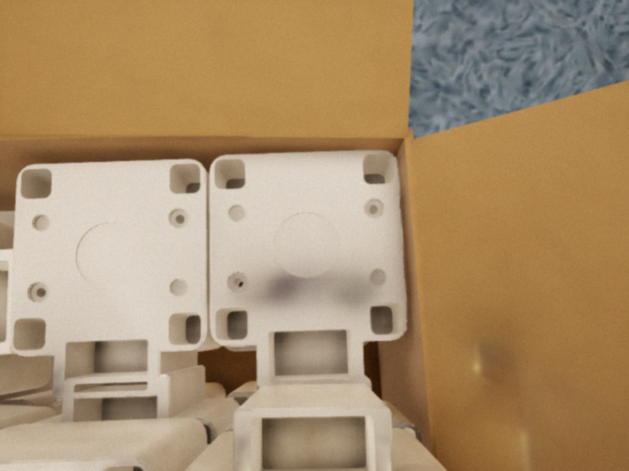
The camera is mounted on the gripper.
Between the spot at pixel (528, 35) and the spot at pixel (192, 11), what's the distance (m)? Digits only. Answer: 0.510
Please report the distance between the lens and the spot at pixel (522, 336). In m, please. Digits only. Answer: 0.155
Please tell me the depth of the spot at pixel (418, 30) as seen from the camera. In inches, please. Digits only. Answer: 22.8
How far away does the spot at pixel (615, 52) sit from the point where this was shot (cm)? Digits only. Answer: 57.6
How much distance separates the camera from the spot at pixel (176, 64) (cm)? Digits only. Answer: 16.1
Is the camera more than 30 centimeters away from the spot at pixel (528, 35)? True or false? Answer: True
